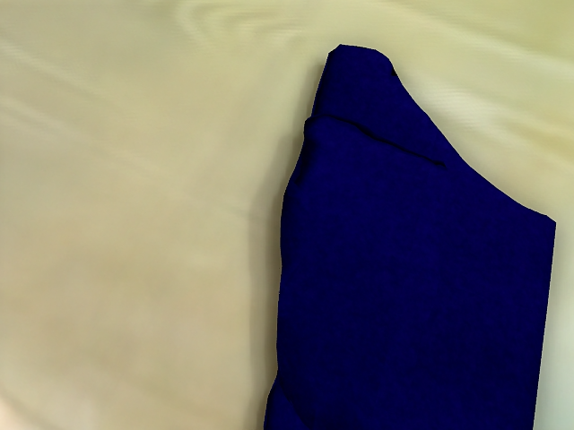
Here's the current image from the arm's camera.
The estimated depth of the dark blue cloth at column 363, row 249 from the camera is 18.7 centimetres.
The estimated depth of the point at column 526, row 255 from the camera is 18.9 centimetres.
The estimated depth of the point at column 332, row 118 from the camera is 20.9 centimetres.
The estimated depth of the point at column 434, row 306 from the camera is 18.1 centimetres.
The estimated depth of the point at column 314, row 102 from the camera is 21.3 centimetres.
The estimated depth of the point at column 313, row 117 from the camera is 20.8 centimetres.
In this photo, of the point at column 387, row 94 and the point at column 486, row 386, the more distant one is the point at column 387, row 94.
